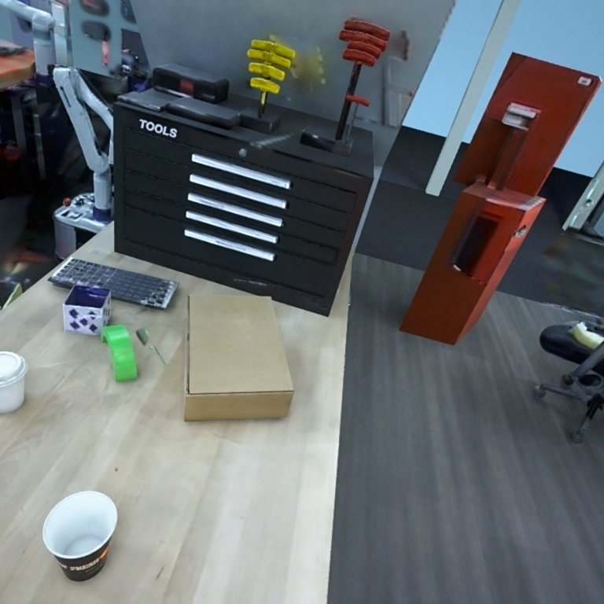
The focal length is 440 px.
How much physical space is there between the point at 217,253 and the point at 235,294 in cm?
12.6

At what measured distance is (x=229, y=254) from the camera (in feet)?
4.02

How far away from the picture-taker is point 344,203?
3.562ft

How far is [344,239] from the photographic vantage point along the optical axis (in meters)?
1.14

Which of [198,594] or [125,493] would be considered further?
[125,493]

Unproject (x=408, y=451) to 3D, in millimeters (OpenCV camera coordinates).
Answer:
(499, 701, 2058)

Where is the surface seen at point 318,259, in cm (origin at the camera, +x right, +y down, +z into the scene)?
(4.5, -11.3, 118.0)

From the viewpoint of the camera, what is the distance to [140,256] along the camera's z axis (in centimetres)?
128.8

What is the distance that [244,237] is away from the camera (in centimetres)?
118.9

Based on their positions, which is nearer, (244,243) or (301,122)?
(244,243)

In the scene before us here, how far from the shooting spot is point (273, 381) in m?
0.90

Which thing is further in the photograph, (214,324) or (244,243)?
(244,243)

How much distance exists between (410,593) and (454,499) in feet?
1.57

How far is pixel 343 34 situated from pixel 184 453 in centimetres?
97.9

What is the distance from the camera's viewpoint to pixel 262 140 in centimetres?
108.7

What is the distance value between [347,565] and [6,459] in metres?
1.27

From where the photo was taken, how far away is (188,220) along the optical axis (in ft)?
3.92

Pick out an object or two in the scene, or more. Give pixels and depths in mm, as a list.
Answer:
- brown cardboard box (247, 370): 908 mm
- paper cup (71, 542): 652 mm
